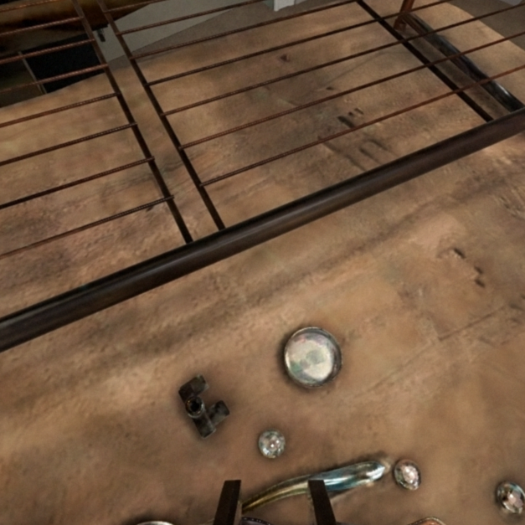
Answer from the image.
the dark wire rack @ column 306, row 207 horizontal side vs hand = right
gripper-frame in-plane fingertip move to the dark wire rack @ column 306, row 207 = right: 1.7 centimeters; up: 13.0 centimeters
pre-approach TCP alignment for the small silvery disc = right: 2.7 centimeters; up: 3.1 centimeters
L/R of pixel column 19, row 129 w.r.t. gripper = left
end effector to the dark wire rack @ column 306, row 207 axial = 2.8 centimeters
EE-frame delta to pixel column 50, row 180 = left: 21.9 centimeters; up: 19.4 centimeters; forward: 20.5 centimeters
